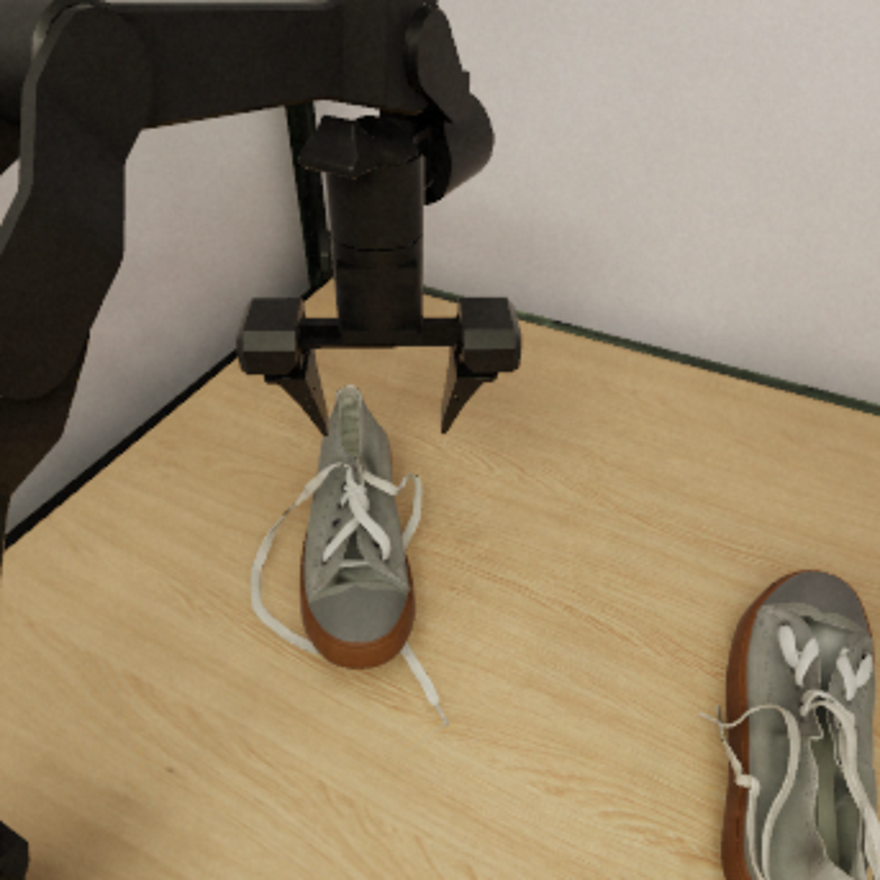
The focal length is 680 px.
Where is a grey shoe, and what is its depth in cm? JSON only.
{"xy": [365, 604], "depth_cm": 48.1}
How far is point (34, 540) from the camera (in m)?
0.583
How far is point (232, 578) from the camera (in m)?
0.555
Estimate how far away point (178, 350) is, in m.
0.756
